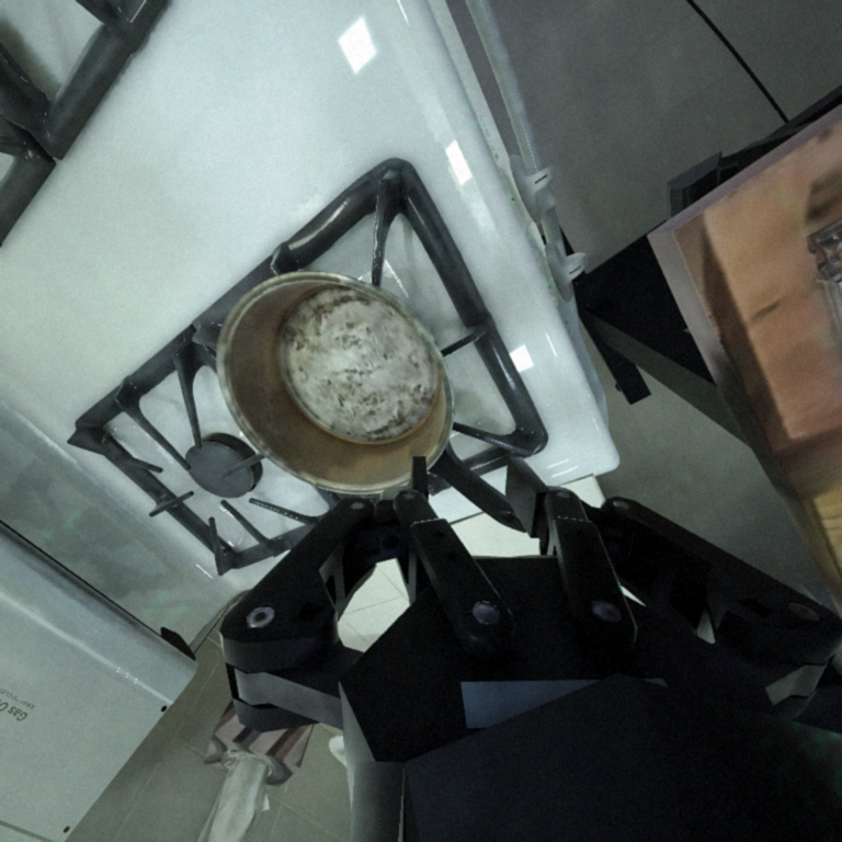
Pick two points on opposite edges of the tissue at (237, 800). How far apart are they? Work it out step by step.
True span ≈ 5.5 cm
Edge pixels: (221, 796), (266, 809)
Apparent span = √((266 - 221)² + (809 - 796)²) = 47 px
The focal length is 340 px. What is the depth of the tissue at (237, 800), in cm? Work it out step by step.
Distance from the camera = focal length · true span / apparent span = 340 · 5.5 / 47 = 39.8 cm
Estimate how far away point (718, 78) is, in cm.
82.2
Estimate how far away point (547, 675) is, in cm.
6.4
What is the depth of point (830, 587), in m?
0.417
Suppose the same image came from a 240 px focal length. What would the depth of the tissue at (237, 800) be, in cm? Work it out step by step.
Distance from the camera = focal length · true span / apparent span = 240 · 5.5 / 47 = 28.1 cm
